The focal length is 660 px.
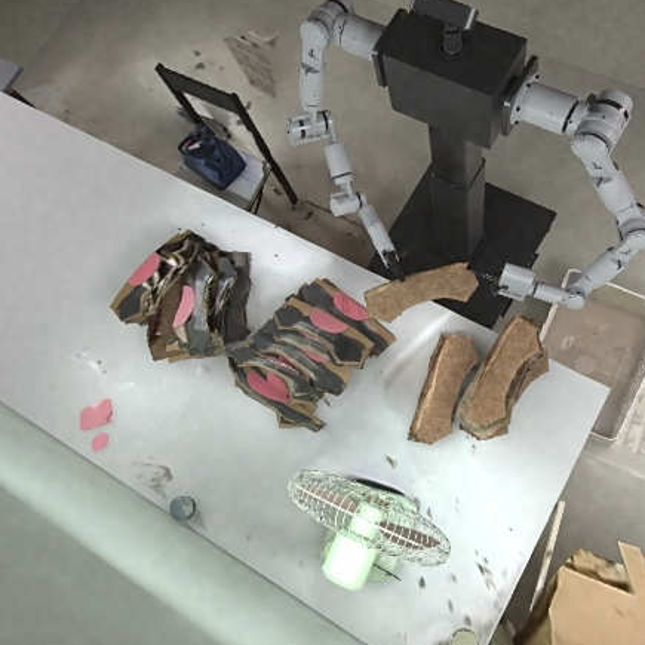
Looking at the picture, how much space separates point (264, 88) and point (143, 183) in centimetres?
119.3

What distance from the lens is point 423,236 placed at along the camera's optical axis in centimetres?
271.2

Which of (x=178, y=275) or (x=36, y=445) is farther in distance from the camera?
(x=178, y=275)

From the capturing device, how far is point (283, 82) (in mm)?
3445

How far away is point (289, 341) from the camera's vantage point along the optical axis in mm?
2135

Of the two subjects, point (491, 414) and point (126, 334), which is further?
point (126, 334)

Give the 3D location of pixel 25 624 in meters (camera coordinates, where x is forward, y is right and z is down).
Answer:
(0.978, -0.432, 0.441)

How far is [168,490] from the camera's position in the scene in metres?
2.180

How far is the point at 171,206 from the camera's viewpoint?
8.217ft

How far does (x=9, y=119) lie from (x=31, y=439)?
4.758ft

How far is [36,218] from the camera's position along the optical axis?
2620 mm

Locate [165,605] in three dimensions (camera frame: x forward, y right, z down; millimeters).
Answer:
(1353, -319, 576)

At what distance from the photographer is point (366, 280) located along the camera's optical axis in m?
2.249

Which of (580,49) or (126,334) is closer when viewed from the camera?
(126,334)

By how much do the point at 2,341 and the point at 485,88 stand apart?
1933 millimetres

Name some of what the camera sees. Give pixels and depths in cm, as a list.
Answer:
- light green desk fan [381,524]: 161.2 cm
- brown sheet [426,283]: 199.7 cm
- chair [246,196]: 279.9 cm

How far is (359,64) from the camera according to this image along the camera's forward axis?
3.379 meters

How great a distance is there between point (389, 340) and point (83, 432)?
1100 mm
